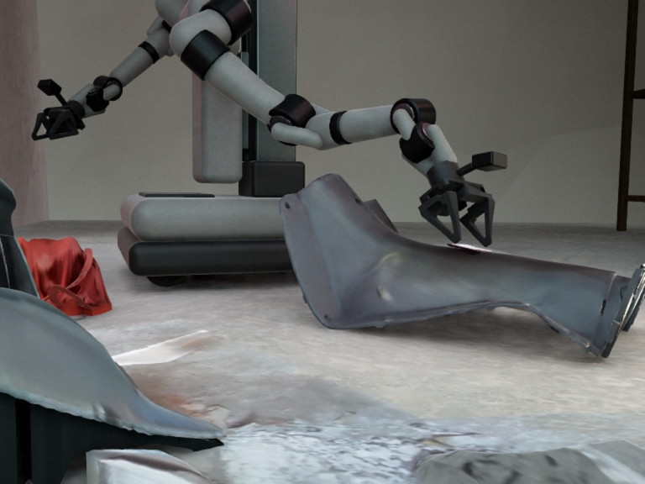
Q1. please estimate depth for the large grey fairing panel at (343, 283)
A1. 1.103m

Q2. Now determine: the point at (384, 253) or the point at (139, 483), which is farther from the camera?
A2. The point at (384, 253)

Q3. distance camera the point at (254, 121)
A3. 1.578m

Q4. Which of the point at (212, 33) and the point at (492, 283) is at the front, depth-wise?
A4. The point at (492, 283)

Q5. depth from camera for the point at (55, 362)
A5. 0.478m

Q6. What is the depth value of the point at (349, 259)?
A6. 1.114m

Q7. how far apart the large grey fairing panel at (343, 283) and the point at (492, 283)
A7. 0.242m

